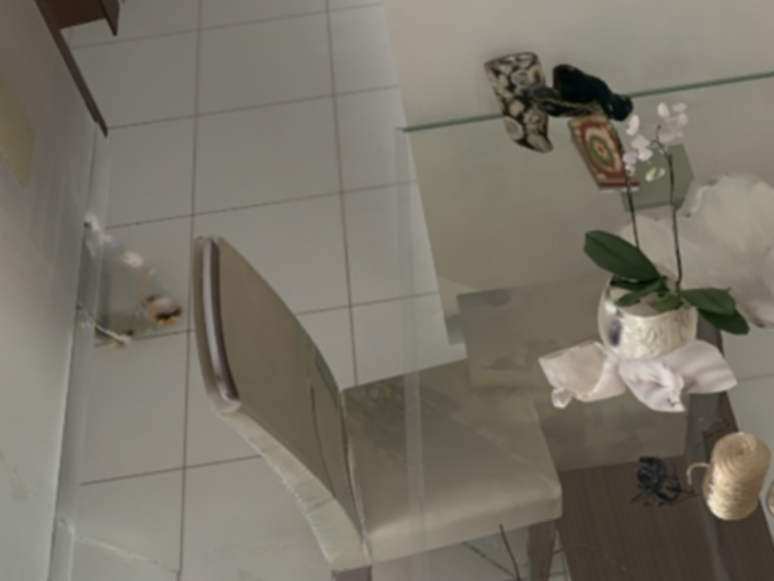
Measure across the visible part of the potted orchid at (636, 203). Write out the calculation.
Real size ≈ 43.0 cm
Edge pixels: (611, 116), (679, 348)
Size in the image = √((679 - 611)² + (348 - 116)²) = 242 px
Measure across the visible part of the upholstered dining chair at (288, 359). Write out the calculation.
Real size ≈ 75.1 cm
Edge pixels: (219, 235), (399, 556)
Size in the image = √((399 - 219)² + (556 - 235)²) = 368 px
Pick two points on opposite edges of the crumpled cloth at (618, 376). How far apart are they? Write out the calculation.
Real size ≈ 33.8 cm
Edge pixels: (548, 378), (733, 375)
Size in the image = √((733 - 548)² + (378 - 375)²) = 185 px
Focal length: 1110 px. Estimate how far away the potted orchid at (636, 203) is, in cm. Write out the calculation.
Depth = focal length × real size / size in the image = 1110 × 43.0 / 242 = 197.2 cm
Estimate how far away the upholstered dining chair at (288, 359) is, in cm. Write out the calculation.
Depth = focal length × real size / size in the image = 1110 × 75.1 / 368 = 226.5 cm
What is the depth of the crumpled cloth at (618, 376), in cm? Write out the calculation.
Depth = focal length × real size / size in the image = 1110 × 33.8 / 185 = 202.8 cm
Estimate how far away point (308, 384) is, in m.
2.267
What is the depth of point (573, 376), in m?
2.023
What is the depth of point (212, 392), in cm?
186.1
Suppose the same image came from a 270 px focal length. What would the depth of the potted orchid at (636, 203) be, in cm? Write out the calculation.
Depth = focal length × real size / size in the image = 270 × 43.0 / 242 = 48.0 cm
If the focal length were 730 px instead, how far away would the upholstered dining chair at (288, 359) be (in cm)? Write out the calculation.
Depth = focal length × real size / size in the image = 730 × 75.1 / 368 = 149.0 cm
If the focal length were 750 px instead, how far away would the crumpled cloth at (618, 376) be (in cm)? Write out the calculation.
Depth = focal length × real size / size in the image = 750 × 33.8 / 185 = 137.0 cm
